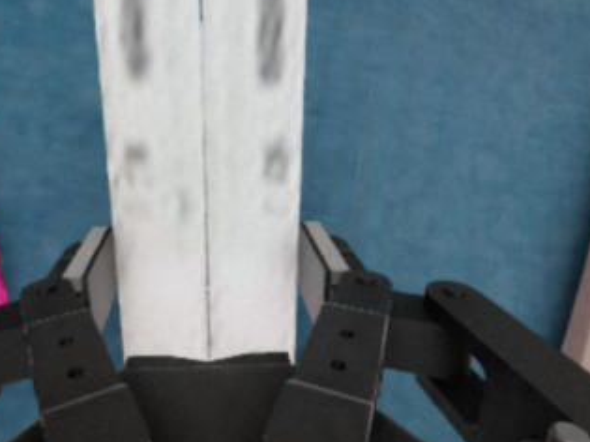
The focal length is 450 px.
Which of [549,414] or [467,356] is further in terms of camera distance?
[467,356]

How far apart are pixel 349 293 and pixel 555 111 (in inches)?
8.67

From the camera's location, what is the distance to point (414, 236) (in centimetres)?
23.9

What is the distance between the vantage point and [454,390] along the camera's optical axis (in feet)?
0.368

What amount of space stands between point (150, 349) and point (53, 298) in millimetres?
66

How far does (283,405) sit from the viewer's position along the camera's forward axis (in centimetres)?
6.5

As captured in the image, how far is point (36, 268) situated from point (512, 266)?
0.230 m

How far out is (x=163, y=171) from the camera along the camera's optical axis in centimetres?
13.5

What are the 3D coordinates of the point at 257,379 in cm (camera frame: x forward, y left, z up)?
(8.1, 0.8, -2.7)

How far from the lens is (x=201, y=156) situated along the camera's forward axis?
13.5 cm

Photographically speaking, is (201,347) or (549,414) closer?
(549,414)

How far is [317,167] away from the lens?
23.8 centimetres

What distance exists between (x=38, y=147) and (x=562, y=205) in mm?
272

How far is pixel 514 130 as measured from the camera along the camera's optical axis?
0.264 metres

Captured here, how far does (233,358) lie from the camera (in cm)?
8.7

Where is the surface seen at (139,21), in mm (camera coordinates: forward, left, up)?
(118, 45, 57)

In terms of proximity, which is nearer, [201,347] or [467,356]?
[467,356]
